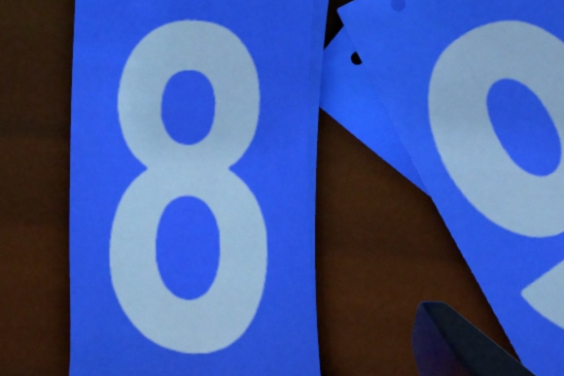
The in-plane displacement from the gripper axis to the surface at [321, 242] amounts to 4.5 centimetres right and 4.3 centimetres down.
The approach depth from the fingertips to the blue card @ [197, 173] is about 8.8 centimetres.
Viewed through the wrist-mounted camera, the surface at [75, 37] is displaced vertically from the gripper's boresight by 1.8 centimetres up.
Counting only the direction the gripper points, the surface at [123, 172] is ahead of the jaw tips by 8.9 centimetres.
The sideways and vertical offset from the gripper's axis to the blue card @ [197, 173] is 0.4 centimetres right and 2.1 centimetres down.
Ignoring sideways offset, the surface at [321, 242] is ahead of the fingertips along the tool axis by 8.0 centimetres.
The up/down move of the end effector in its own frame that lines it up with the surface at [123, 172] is 2.1 centimetres down.
